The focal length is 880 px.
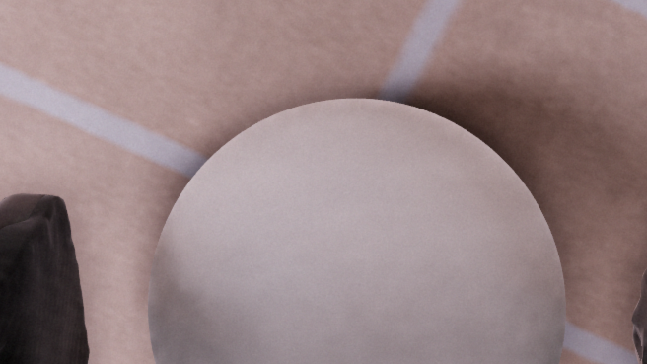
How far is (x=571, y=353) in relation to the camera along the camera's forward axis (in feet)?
0.366

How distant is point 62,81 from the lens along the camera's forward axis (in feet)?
0.329

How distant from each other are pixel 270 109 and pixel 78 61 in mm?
23

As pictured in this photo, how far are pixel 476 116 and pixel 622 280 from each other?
0.028m

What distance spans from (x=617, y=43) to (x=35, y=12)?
0.215 ft

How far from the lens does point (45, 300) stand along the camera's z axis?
0.078 m

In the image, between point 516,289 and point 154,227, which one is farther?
point 154,227

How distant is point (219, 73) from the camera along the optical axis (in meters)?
0.101

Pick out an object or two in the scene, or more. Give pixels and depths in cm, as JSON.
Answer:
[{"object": "white table tennis ball", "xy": [330, 277], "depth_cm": 6.7}]

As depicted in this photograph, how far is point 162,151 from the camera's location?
0.103m

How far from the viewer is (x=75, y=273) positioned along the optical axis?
8.9 cm

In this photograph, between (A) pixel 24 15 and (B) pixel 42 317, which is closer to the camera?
(B) pixel 42 317

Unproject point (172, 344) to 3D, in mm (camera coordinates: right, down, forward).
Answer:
(-13, 14, 75)

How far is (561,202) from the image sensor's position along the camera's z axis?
105 mm

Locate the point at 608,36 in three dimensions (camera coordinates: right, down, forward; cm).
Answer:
(3.2, -1.6, 10.0)

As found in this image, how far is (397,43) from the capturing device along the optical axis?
9.9 cm
